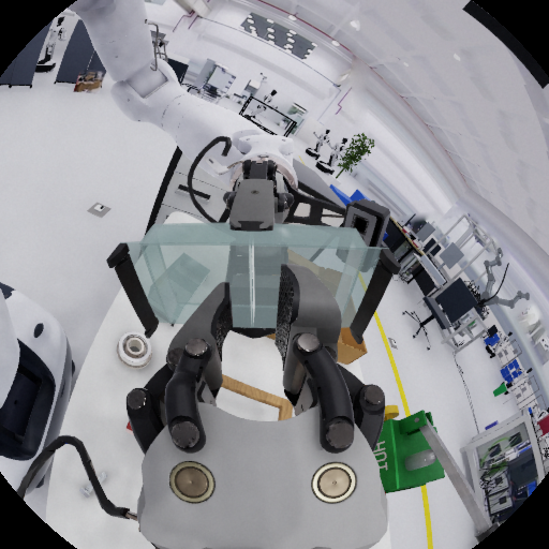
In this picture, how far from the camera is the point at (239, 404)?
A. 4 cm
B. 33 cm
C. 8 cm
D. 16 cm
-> B. 33 cm
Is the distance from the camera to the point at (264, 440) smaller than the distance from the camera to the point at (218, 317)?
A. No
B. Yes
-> B. Yes
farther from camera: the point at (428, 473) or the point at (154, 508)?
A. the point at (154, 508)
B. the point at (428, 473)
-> B. the point at (428, 473)
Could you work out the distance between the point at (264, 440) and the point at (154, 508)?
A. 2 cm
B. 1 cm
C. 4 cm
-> C. 4 cm
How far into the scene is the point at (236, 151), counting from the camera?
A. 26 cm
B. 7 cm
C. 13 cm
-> A. 26 cm
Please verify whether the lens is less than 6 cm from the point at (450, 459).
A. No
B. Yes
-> A. No
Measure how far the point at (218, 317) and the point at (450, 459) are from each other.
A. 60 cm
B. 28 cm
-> B. 28 cm
